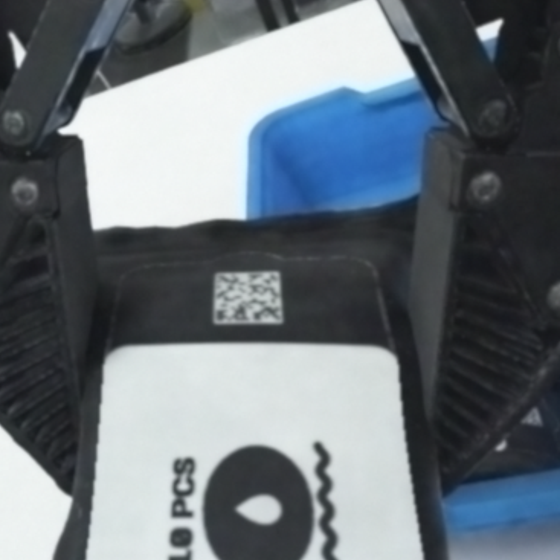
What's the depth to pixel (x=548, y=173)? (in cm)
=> 11.7cm
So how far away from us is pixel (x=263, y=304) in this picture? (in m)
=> 0.140m
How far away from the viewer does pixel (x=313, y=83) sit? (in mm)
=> 662mm
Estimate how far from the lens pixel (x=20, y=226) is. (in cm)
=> 11.8cm
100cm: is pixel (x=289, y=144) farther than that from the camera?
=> No
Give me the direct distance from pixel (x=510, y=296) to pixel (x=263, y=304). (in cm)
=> 4.6cm
